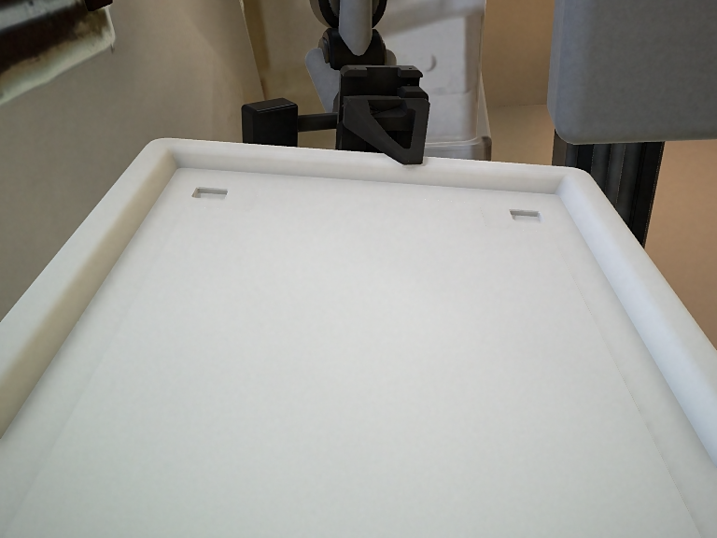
Question: Which one is closer up, the spot at pixel (341, 423) or the spot at pixel (132, 510)?
Answer: The spot at pixel (132, 510)

Question: Please tell me the depth of the spot at pixel (248, 514) as seen from the camera. In m, please.
Answer: 0.199 m

Question: The spot at pixel (268, 228) closer than the spot at pixel (529, 513)?
Answer: Nope

Question: How far apart, point to point, are the spot at pixel (248, 514) and the spot at pixel (132, 510), in m?
Answer: 0.038 m

Question: Now find how far the spot at pixel (529, 513) is from the spot at pixel (503, 444). In m, please.
Answer: 0.030 m

Question: How far does the spot at pixel (503, 444) lie from the point of view of this shot, in m?
Answer: 0.231 m

